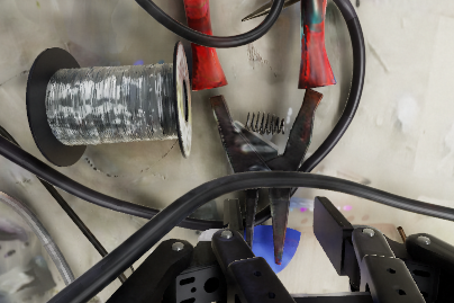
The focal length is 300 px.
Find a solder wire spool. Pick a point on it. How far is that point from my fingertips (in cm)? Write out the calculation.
Where the fingertips would meet: pixel (275, 212), depth ≈ 16.4 cm
Solder wire spool: pixel (58, 92), depth ≈ 11.7 cm
Ahead = object depth - fingertip depth = 11.7 - 16.4 = -4.7 cm
Right of the fingertips ≈ -9.2 cm
Down from the fingertips ≈ -6.2 cm
Distance = √(ahead² + right² + down²) = √((-4.7)² + (-9.2)² + (-6.2)²) = 12.0 cm
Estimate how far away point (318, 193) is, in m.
0.172
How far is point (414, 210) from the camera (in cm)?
16.1
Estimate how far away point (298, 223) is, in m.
0.174
